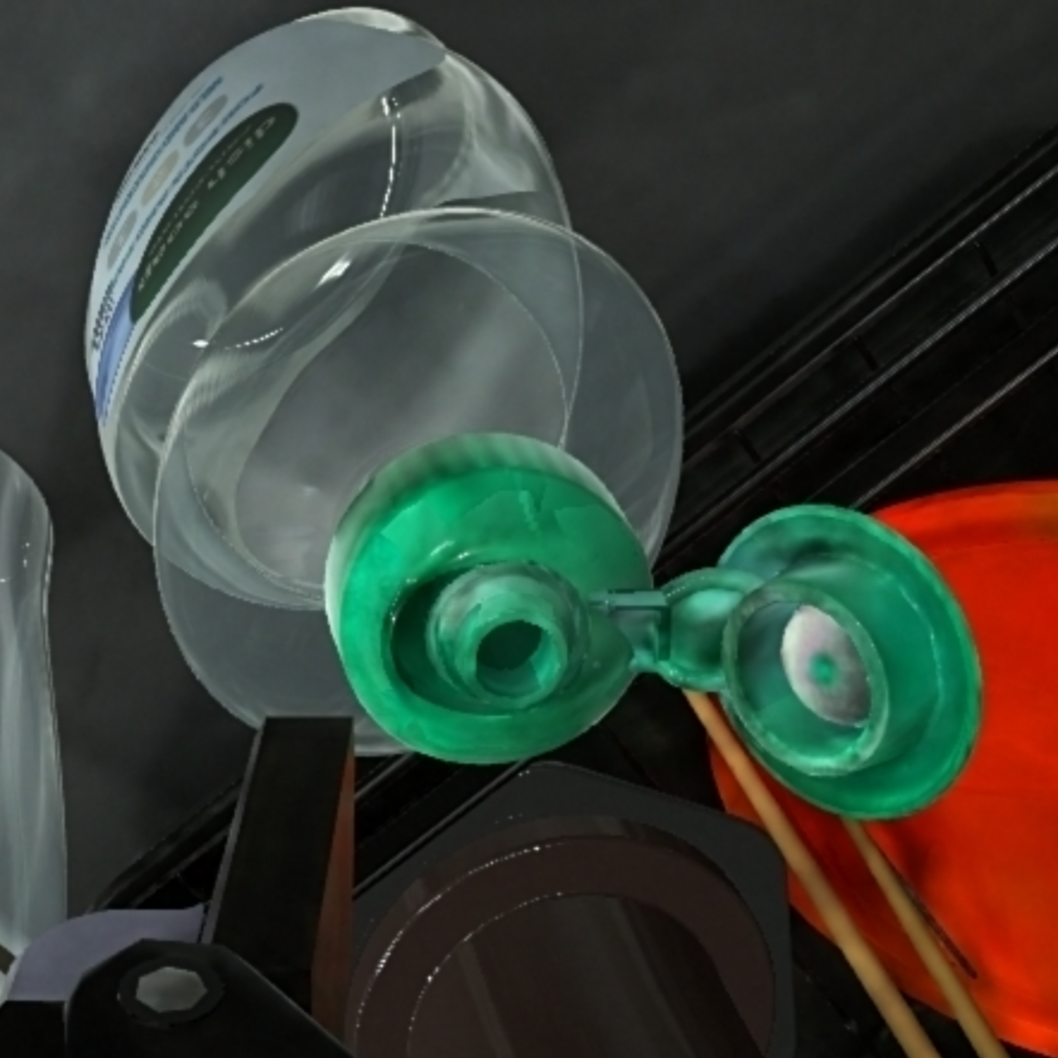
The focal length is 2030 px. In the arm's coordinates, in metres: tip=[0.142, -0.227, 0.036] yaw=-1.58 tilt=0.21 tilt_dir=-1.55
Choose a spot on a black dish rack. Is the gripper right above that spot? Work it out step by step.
Black dish rack: at (982, 388)
Going straight down, the gripper lands at: (754, 699)
Error right in the picture: about 0.071 m
Error up in the picture: about -0.003 m
Picture right, in the arm's axes = (cos(yaw), sin(yaw)) = (cos(-1.58), sin(-1.58)) = (-0.009, -1.000)
Picture up, in the arm's axes = (-sin(yaw), cos(yaw)) = (1.000, -0.009)
Move = error right * picture right + error up * picture up = 0.071 * (-0.009, -1.000) + (-0.003) * (1.000, -0.009) = (-0.004, -0.071) m
Goal = tip + move = (0.142, -0.227) + (-0.004, -0.071) = (0.138, -0.298) m
Distance to move = sqrt((-0.004)^2 + (-0.071)^2) = 0.071 m
Lined up (within 0.02 m)? 0.071 >= 0.02, so no
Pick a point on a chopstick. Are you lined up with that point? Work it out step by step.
Chopstick: at (920, 939)
Going straight down, the gripper lands at: (754, 699)
Error right in the picture: about 0.108 m
Error up in the picture: about -0.140 m
Picture right, in the arm's axes = (cos(yaw), sin(yaw)) = (cos(-1.58), sin(-1.58)) = (-0.009, -1.000)
Picture up, in the arm's axes = (-sin(yaw), cos(yaw)) = (1.000, -0.009)
Move = error right * picture right + error up * picture up = 0.108 * (-0.009, -1.000) + (-0.140) * (1.000, -0.009) = (-0.141, -0.107) m
Goal = tip + move = (0.142, -0.227) + (-0.141, -0.107) = (0.001, -0.334) m
Distance to move = sqrt((-0.141)^2 + (-0.107)^2) = 0.177 m
Lined up (within 0.02 m)? 0.177 >= 0.02, so no
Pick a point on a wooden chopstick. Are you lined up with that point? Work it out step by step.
Wooden chopstick: at (908, 1023)
Going straight down, the gripper lands at: (754, 699)
Error right in the picture: about 0.108 m
Error up in the picture: about -0.162 m
Picture right, in the arm's axes = (cos(yaw), sin(yaw)) = (cos(-1.58), sin(-1.58)) = (-0.009, -1.000)
Picture up, in the arm's axes = (-sin(yaw), cos(yaw)) = (1.000, -0.009)
Move = error right * picture right + error up * picture up = 0.108 * (-0.009, -1.000) + (-0.162) * (1.000, -0.009) = (-0.163, -0.107) m
Goal = tip + move = (0.142, -0.227) + (-0.163, -0.107) = (-0.021, -0.334) m
Distance to move = sqrt((-0.163)^2 + (-0.107)^2) = 0.195 m
Lined up (within 0.02 m)? 0.195 >= 0.02, so no
